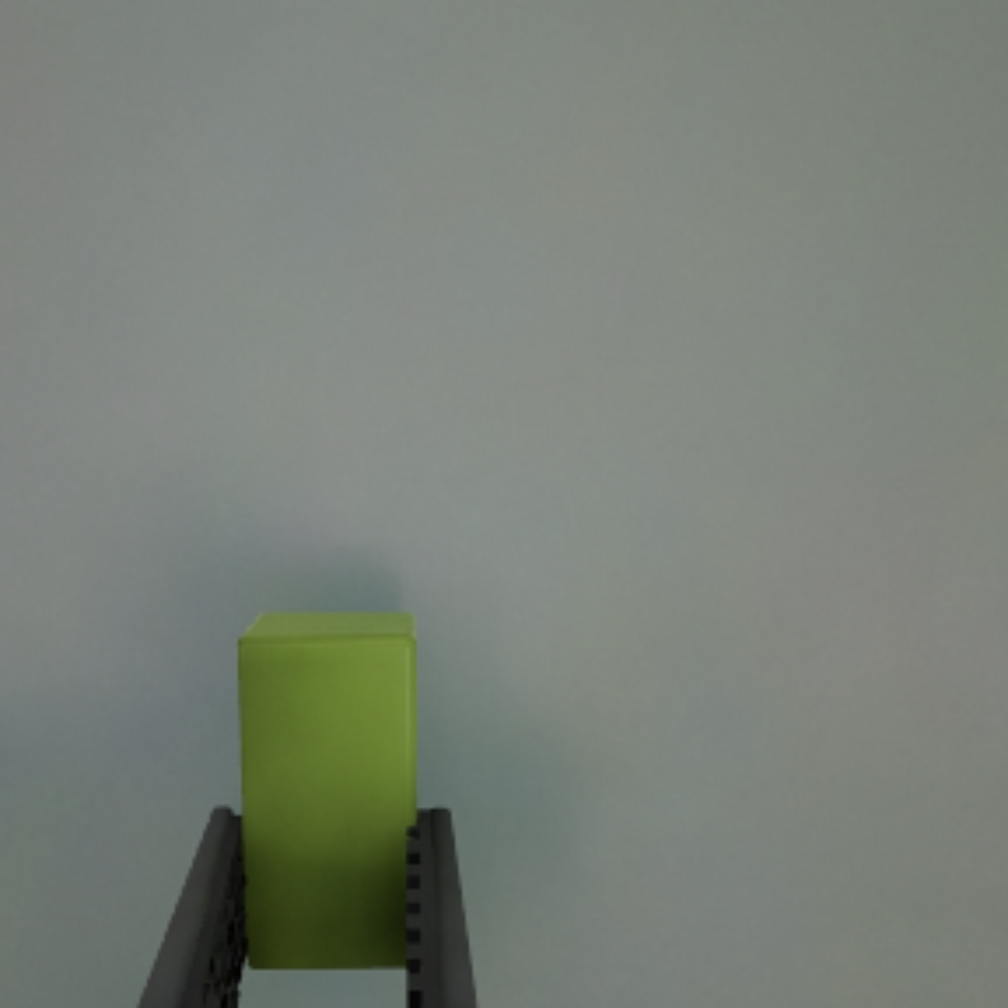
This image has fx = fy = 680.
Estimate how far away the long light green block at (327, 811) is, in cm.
11.3
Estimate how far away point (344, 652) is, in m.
0.107
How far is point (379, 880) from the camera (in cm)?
11.1
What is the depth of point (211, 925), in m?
0.097
